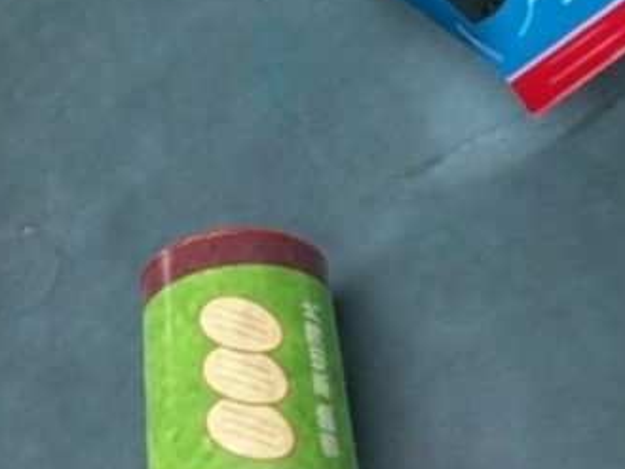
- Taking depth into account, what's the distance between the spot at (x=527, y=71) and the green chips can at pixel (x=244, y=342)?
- 5.0 inches
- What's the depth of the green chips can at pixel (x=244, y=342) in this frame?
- 11.3 inches
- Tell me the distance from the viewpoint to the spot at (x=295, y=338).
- 11.6 inches
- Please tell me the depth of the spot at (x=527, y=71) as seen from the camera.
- 12.1 inches
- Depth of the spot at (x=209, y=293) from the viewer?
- 11.7 inches
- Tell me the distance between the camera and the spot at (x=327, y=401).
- 11.4 inches
